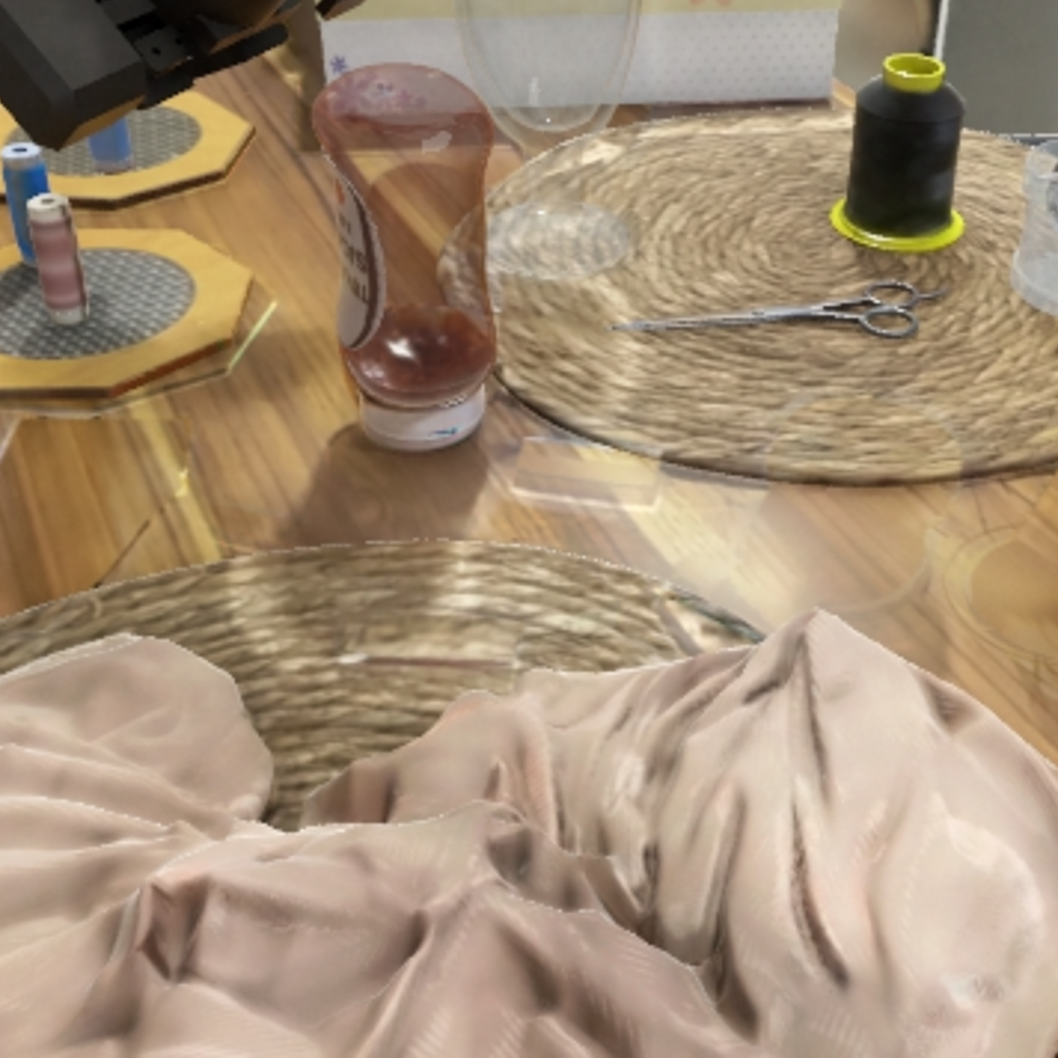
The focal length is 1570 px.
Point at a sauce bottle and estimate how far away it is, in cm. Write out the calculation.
Location: (423, 283)
Endpoints: (401, 62), (410, 406)
Size in pixels = sqrt((410 - 401)^2 + (406 - 62)^2) = 344 px
Actual size ≈ 12.4 cm
Depth = focal length * actual size / size in pixels = 1570 * 12.4 / 344 = 56.6 cm
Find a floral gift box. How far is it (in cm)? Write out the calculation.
Location: (750, 40)
Endpoints: (727, 12), (729, 100)
Size in pixels = sqrt((729 - 727)^2 + (100 - 12)^2) = 88 px
Actual size ≈ 5.2 cm
Depth = focal length * actual size / size in pixels = 1570 * 5.2 / 88 = 92.8 cm
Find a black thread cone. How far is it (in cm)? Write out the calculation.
Location: (907, 90)
Endpoints: (895, 252), (900, 53)
Size in pixels = sqrt((900 - 895)^2 + (252 - 53)^2) = 199 px
Actual size ≈ 9.4 cm
Depth = focal length * actual size / size in pixels = 1570 * 9.4 / 199 = 74.2 cm
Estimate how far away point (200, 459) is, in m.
0.591
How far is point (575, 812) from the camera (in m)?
0.398
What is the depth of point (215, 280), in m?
0.694
